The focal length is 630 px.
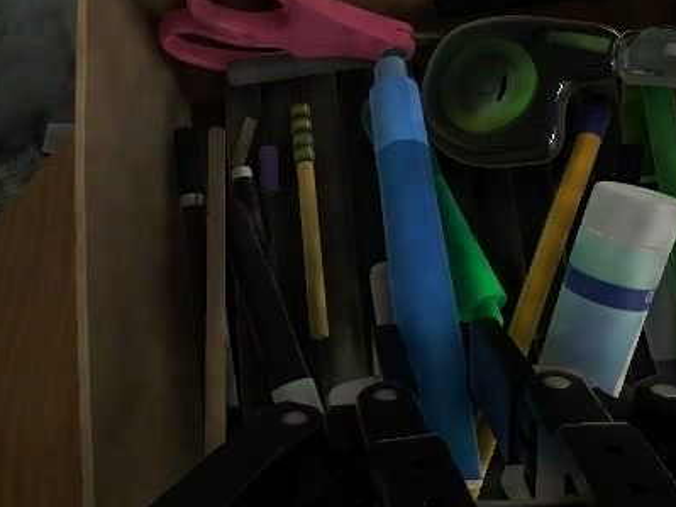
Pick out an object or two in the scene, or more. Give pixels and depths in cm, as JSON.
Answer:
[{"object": "wooden pencil", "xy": [214, 331], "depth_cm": 17.6}, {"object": "correction tape dispenser", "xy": [468, 104], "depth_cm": 20.5}, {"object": "glue stick", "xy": [578, 341], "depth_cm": 16.3}, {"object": "pink scissors", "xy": [312, 22], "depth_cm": 20.2}]

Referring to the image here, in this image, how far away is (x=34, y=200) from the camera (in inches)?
10.18

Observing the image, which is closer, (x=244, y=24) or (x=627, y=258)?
(x=627, y=258)

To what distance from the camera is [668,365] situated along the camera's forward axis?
0.18 metres

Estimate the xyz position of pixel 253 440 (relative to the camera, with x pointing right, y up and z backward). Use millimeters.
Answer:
(-15, -34, -112)

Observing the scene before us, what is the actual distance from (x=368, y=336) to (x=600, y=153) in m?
0.10

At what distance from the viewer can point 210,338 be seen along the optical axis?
0.17m

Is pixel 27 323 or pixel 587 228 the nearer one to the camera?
pixel 587 228

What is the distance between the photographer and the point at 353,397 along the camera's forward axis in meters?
0.14

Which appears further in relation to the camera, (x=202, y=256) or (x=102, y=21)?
(x=202, y=256)

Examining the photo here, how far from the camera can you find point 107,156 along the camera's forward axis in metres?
0.16

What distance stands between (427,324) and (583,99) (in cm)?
12.2

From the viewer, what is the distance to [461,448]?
154 millimetres

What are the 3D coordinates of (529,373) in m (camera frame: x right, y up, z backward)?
(0.041, -0.026, -0.135)

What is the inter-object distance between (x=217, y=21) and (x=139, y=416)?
0.12 metres

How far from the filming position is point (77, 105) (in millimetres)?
152

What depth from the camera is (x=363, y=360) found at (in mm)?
212

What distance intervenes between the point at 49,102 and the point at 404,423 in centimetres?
68.2
